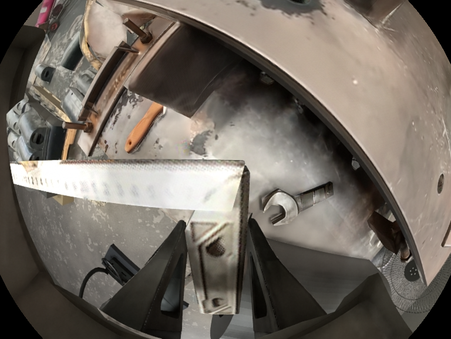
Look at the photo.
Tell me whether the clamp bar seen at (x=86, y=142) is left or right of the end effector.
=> left
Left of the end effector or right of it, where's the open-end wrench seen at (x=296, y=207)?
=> right
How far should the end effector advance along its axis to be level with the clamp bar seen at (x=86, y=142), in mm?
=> 187 mm
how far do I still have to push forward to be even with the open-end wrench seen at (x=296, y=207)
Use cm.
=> 10.0 cm
